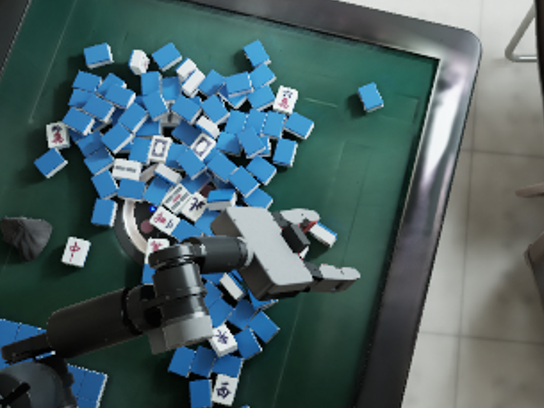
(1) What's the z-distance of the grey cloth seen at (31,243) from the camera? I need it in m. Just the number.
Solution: 1.67
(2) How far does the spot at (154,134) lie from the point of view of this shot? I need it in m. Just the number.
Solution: 1.69
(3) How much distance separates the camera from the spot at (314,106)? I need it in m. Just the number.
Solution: 1.70
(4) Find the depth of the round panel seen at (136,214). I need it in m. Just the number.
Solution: 1.68
